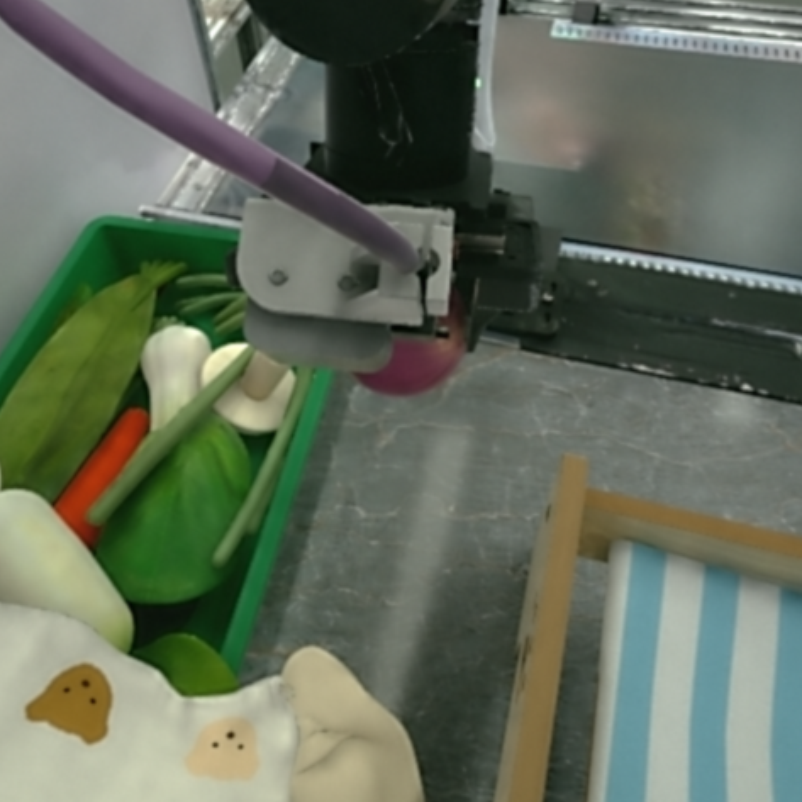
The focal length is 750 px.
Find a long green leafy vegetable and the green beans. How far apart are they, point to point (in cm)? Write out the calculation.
Long green leafy vegetable: at (102, 348), depth ≈ 56.2 cm
Green beans: at (173, 426), depth ≈ 49.9 cm
Gap in the image plane ≈ 8.6 cm
Depth gap = 56.2 − 49.9 = 6.3 cm
Straight-line distance = √(gap in the image plane² + depth gap²) = √(8.6² + 6.3²) = 10.7 cm
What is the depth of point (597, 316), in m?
0.634
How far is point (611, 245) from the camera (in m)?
0.681
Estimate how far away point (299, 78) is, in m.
0.872
